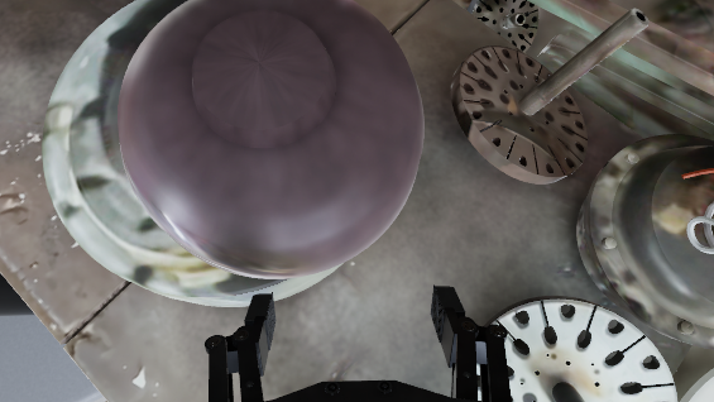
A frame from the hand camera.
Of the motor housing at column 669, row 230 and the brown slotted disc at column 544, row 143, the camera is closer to the motor housing.
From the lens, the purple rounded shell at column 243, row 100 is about 0.173 m away.
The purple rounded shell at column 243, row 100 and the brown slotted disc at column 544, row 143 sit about 0.264 m from each other.
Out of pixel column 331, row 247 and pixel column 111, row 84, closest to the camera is pixel column 331, row 247.
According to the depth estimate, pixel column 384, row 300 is 0.329 m from the camera.
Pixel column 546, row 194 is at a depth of 0.362 m.
